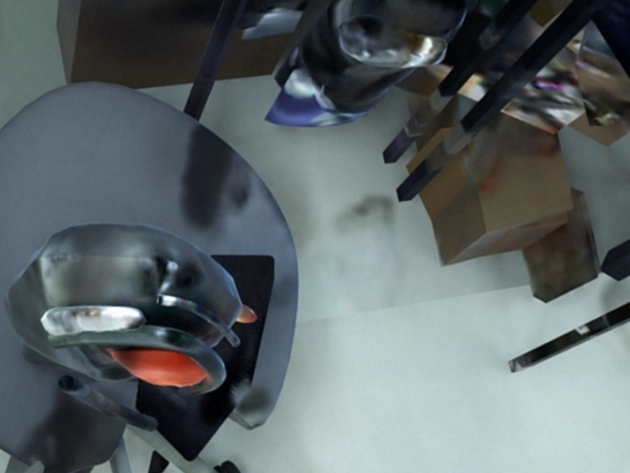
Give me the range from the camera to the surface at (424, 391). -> 7.4 ft
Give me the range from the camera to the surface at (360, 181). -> 7.7 ft
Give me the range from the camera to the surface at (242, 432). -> 7.1 ft
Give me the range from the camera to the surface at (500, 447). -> 7.5 ft
